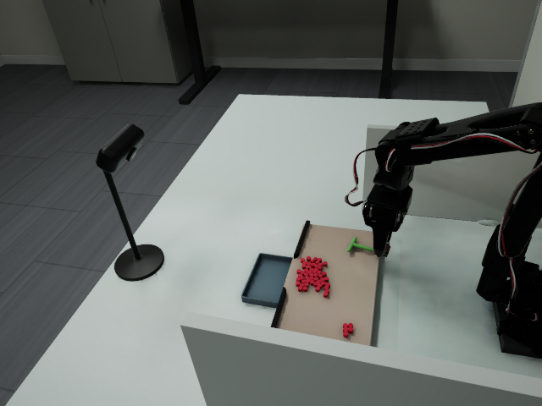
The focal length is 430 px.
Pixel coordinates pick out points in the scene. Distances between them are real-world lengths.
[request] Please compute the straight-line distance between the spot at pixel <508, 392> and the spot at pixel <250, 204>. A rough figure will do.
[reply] roughly 56 cm
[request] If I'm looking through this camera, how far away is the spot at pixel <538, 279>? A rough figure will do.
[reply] The depth is 46 cm.
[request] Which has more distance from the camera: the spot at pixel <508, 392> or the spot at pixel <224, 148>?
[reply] I'd go with the spot at pixel <224, 148>.
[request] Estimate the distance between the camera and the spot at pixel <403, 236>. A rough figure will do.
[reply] 64 cm.
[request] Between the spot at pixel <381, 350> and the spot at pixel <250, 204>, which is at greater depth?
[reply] The spot at pixel <250, 204> is farther.
